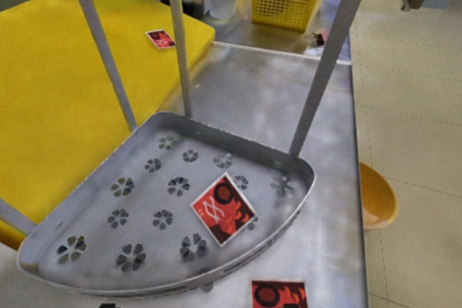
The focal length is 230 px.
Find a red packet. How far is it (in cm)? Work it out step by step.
Location: (218, 210)
Edges: (207, 188), (239, 231)
Size in the image = √((239 - 207)² + (231 - 188)²) = 54 px
Actual size ≈ 6.1 cm
Depth = focal length × actual size / size in the image = 230 × 6.1 / 54 = 26.0 cm
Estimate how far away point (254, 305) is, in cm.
23.2
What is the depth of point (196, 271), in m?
0.224
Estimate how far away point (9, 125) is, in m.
0.319
